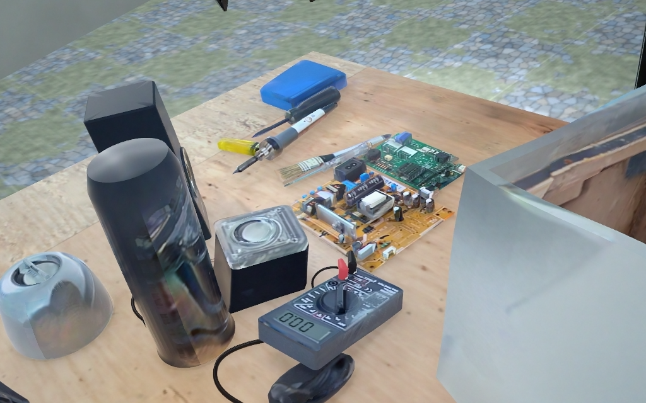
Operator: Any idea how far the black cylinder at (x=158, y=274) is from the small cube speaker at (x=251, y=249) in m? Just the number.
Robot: 0.108
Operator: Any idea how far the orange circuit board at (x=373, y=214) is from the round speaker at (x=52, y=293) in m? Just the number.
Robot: 0.328
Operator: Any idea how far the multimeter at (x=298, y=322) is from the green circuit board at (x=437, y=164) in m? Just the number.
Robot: 0.318
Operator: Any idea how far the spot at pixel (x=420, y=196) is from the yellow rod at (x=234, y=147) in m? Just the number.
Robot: 0.278
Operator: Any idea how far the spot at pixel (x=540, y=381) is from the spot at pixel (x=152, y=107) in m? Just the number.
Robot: 0.424
